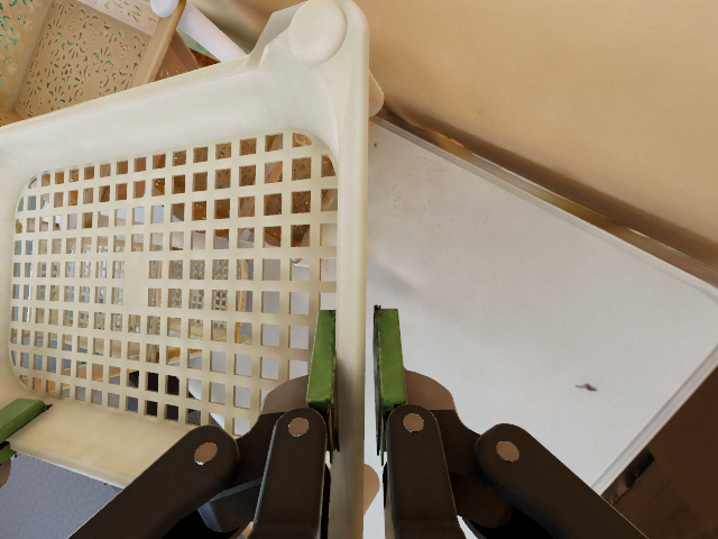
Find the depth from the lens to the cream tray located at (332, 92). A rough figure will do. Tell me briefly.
I'd say 10 cm.
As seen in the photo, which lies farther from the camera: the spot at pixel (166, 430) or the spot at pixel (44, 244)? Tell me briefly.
The spot at pixel (44, 244) sits farther back.
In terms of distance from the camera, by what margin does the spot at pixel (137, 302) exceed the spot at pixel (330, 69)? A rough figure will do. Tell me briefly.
By about 8 cm.
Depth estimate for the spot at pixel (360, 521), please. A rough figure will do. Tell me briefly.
10 cm from the camera.
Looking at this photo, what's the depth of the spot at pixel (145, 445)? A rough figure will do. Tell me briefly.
I'd estimate 16 cm.
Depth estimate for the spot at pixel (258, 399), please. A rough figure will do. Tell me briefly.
Looks like 15 cm.
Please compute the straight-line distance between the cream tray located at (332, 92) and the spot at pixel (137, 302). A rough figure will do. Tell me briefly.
It comes to 15 cm.
